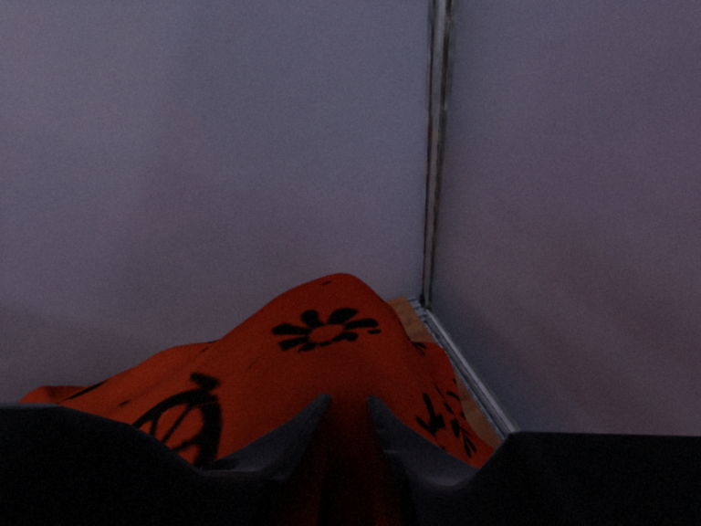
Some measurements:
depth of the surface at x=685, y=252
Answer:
192mm
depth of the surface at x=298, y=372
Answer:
136mm
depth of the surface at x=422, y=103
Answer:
413mm
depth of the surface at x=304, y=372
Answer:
136mm
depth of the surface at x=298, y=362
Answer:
142mm
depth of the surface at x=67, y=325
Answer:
476mm
